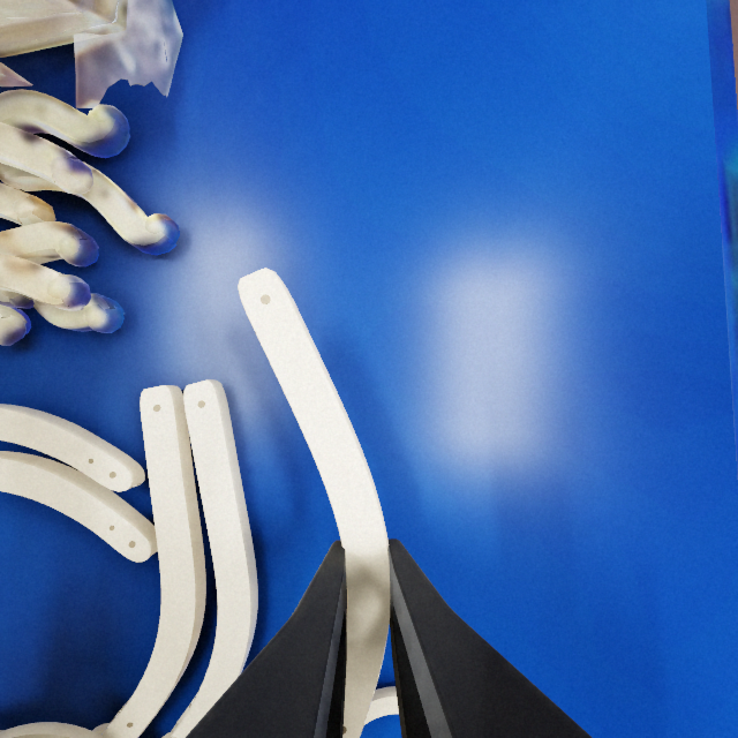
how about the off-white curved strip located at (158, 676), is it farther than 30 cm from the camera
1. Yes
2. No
2
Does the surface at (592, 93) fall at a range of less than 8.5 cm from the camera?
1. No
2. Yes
1
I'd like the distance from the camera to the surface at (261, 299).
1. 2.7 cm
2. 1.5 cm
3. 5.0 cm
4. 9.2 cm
4
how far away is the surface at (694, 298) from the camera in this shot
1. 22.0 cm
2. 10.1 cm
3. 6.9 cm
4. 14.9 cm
4
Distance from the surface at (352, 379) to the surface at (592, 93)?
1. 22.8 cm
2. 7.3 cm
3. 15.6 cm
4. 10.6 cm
3
